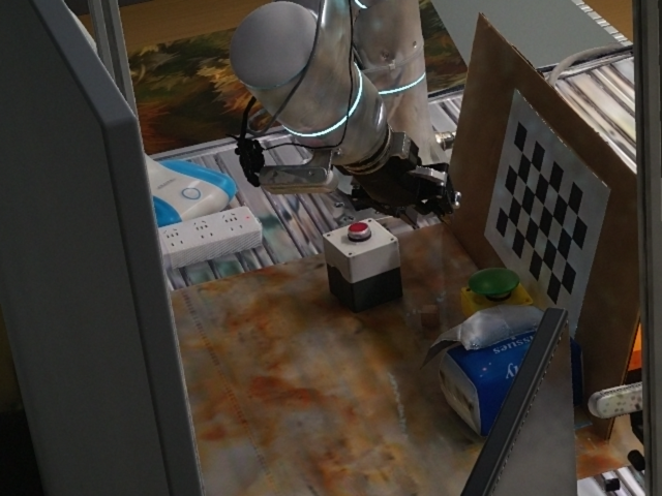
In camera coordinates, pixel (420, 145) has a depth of 255 cm.
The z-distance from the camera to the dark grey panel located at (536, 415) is 141 cm.
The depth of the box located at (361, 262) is 232 cm.
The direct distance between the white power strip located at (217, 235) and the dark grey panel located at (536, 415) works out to 115 cm.
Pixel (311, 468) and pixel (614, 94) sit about 100 cm from each other.
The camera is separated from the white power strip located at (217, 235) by 251 cm.
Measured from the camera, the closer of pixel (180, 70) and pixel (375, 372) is pixel (375, 372).
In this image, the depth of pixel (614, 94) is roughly 282 cm.
